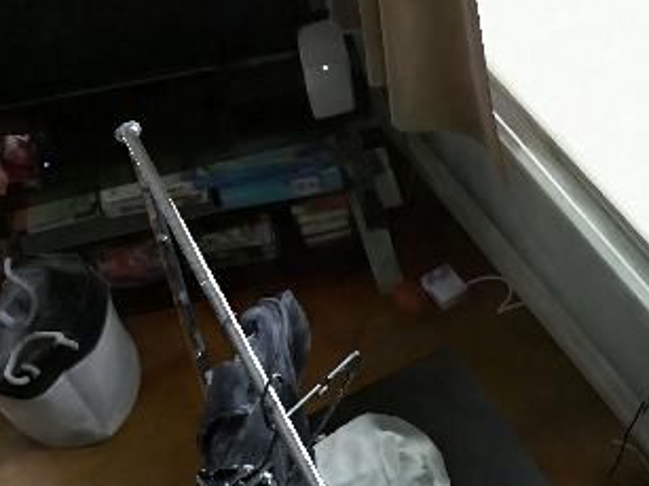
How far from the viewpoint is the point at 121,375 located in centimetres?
402.5

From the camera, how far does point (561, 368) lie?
13.233ft

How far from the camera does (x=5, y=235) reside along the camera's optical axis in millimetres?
3981

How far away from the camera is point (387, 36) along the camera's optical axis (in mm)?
3391

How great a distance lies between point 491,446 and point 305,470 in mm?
1408

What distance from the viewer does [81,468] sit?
402.3 centimetres

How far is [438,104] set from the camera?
3.530 meters

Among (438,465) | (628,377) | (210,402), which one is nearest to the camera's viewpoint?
(210,402)

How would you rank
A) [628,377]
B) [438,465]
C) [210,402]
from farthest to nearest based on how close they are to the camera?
[628,377] → [438,465] → [210,402]

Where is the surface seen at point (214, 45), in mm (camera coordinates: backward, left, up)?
(-3878, 267, 482)

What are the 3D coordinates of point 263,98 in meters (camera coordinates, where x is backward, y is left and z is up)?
(-3.940, 0.152, 0.357)

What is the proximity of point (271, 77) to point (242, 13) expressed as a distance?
0.172 metres

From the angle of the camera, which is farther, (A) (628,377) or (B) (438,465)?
(A) (628,377)

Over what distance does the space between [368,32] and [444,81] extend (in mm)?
217

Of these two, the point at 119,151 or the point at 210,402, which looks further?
the point at 119,151

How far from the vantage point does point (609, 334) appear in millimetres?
3771

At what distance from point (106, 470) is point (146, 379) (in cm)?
28.1

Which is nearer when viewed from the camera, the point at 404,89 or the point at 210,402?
the point at 210,402

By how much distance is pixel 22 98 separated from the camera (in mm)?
3938

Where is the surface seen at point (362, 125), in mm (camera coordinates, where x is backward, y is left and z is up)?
(-3864, -90, 282)

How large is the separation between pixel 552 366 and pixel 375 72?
0.908 meters

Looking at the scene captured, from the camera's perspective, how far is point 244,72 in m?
3.888

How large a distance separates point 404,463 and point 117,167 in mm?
1085
